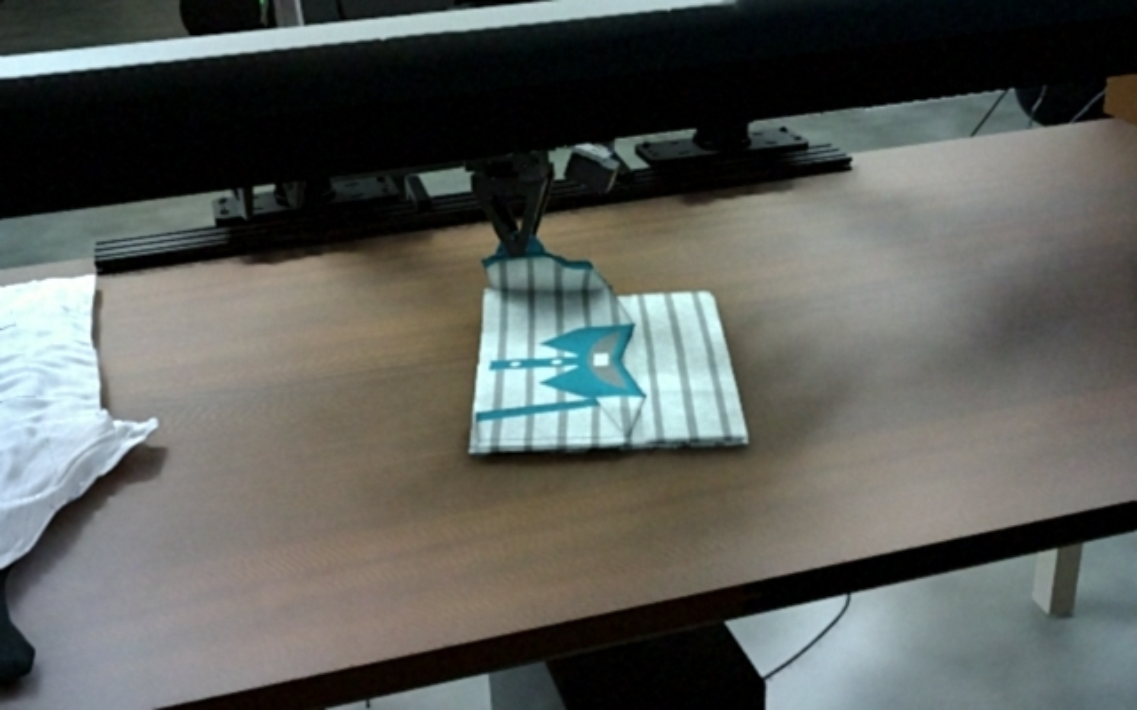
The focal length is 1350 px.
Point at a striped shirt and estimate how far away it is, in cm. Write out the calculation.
Pixel: (665, 386)
Opposite edges: (481, 345), (724, 339)
Size in pixels = √((724 − 481)² + (345 − 339)²) = 243 px
Real size ≈ 21.7 cm
Depth = focal length × real size ÷ size in pixels = 1350 × 21.7 ÷ 243 = 120.6 cm
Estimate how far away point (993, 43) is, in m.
0.593
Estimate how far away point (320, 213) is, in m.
1.527
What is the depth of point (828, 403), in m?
1.105
